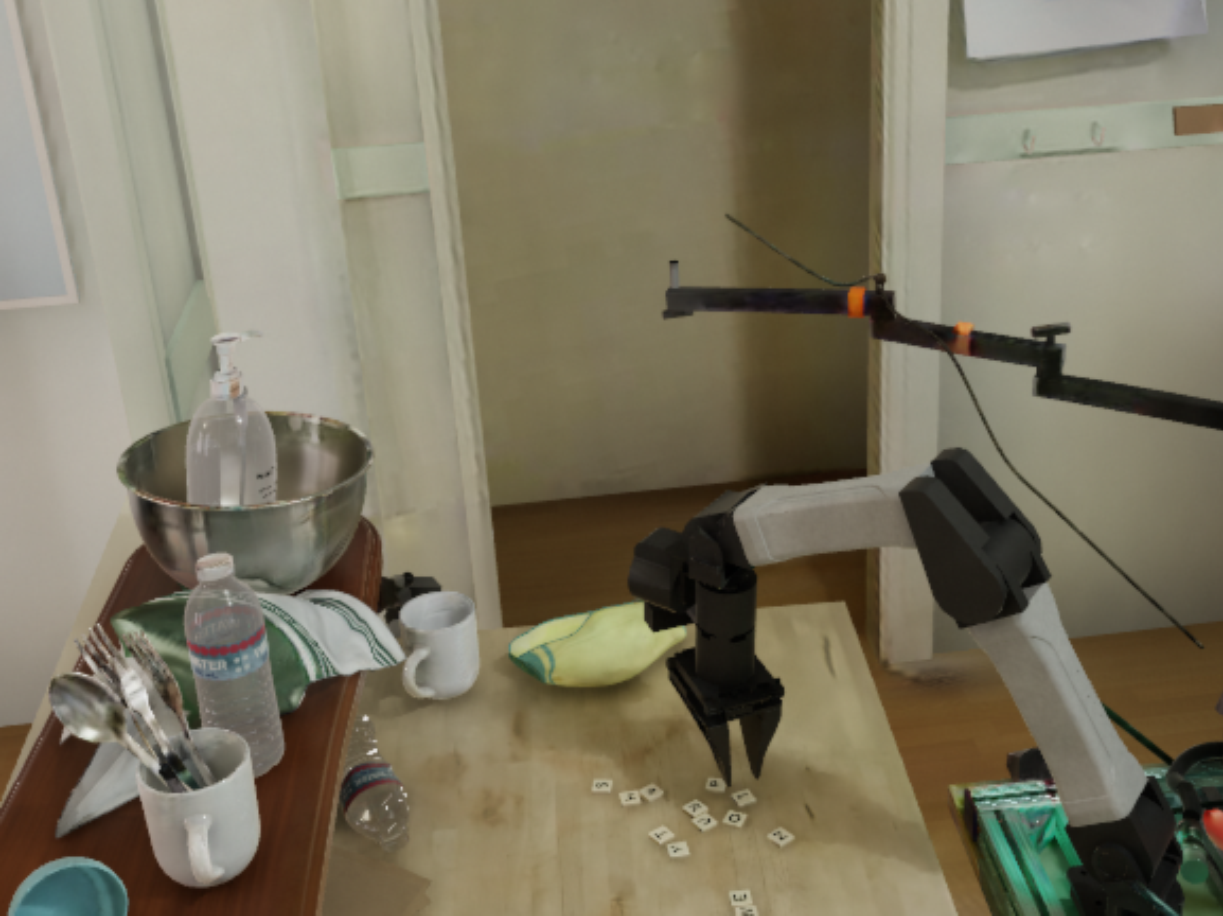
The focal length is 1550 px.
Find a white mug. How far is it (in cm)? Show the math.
Pixel: (450, 641)
Edges: (435, 591), (443, 699)
Size in the image = √((443 − 435)² + (699 − 591)²) = 108 px
Actual size ≈ 11.8 cm
Distance = focal length × actual size / size in the image = 1550 × 11.8 / 108 = 169.4 cm
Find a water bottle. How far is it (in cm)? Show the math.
Pixel: (217, 649)
Edges: (195, 682), (270, 668)
Size in the image = √((270 − 195)² + (682 − 668)²) = 76 px
Actual size ≈ 6.1 cm
Distance = focal length × actual size / size in the image = 1550 × 6.1 / 76 = 124.4 cm
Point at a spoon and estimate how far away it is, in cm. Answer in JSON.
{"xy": [90, 705], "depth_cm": 116.4}
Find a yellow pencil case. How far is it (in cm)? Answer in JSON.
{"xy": [577, 654], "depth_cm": 167.1}
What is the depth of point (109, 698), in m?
1.167
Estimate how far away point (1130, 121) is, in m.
2.920
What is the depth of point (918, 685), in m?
3.265
